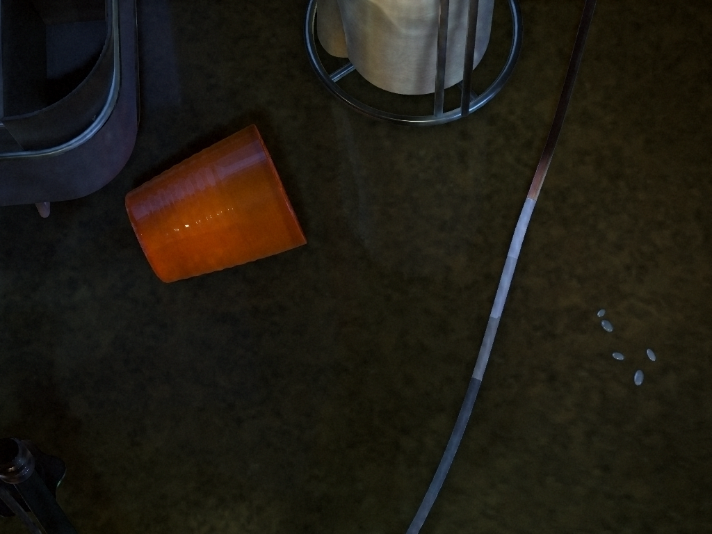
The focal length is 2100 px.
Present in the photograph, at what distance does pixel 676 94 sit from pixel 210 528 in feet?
1.263

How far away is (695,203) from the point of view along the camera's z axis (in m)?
1.254

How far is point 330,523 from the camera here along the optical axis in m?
1.194

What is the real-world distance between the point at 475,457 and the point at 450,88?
232 mm

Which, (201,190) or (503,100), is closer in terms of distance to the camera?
(201,190)

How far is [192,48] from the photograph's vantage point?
1299mm

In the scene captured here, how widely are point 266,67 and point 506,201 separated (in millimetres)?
171

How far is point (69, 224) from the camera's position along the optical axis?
126.2 cm

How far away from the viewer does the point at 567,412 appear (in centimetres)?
121.2

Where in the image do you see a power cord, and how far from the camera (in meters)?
[505,280], 1.187 meters

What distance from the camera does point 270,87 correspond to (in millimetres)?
1288

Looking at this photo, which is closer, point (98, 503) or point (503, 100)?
point (98, 503)

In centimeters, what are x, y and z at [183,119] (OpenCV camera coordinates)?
(-10.5, -9.0, 128.3)

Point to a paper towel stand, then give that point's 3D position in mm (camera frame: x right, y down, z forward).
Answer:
(440, 65), at (48, -116, 1203)

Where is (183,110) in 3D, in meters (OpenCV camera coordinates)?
(-0.105, -0.095, 1.285)

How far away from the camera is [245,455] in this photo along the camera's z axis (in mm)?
1209

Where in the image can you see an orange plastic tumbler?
[219, 209]

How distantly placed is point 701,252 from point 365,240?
0.199m

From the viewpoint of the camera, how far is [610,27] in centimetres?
129.5
